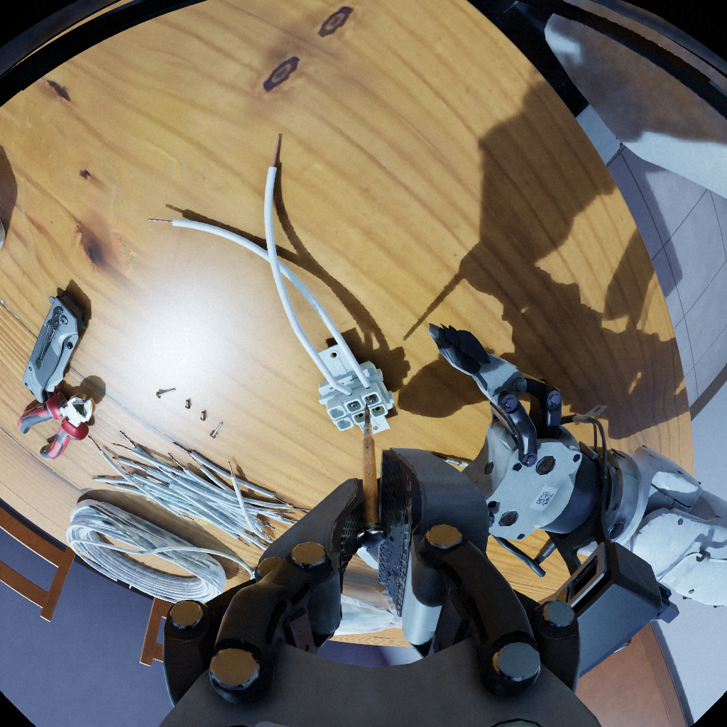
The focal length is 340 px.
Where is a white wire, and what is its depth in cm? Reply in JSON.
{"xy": [292, 280], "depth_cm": 17.8}
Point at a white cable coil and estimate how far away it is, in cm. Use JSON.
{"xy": [106, 522], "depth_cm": 26.9}
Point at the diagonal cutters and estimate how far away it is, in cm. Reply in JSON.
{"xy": [43, 412], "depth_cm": 20.9}
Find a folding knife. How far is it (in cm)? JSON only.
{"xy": [64, 314], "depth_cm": 17.0}
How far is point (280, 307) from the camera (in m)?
0.199
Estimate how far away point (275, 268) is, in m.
0.168
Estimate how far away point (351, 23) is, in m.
0.113
